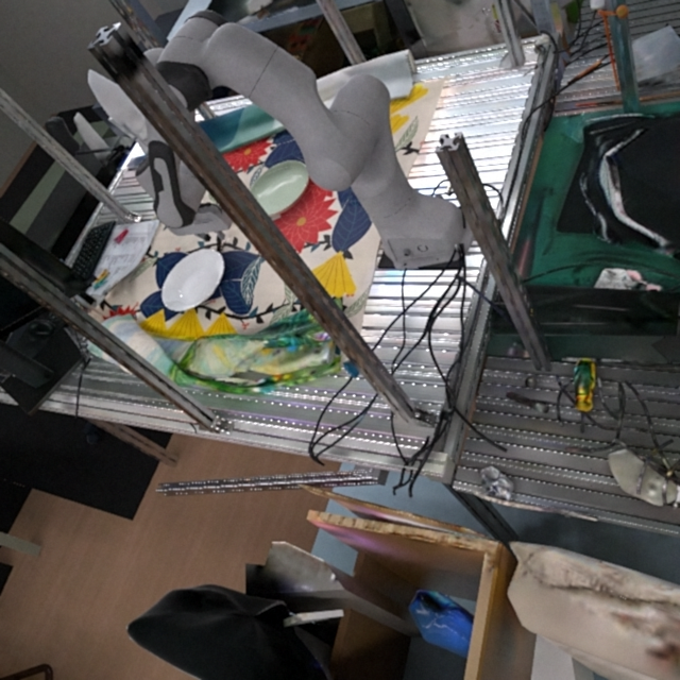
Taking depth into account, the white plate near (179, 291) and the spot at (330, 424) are 0.69 m apart.
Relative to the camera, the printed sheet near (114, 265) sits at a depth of 2.04 m.
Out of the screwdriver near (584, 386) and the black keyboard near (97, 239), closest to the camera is the screwdriver.
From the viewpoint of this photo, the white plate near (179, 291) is 1.82 m away.
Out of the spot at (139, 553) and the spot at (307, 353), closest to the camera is the spot at (307, 353).
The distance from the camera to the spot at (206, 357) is 1.54 m.
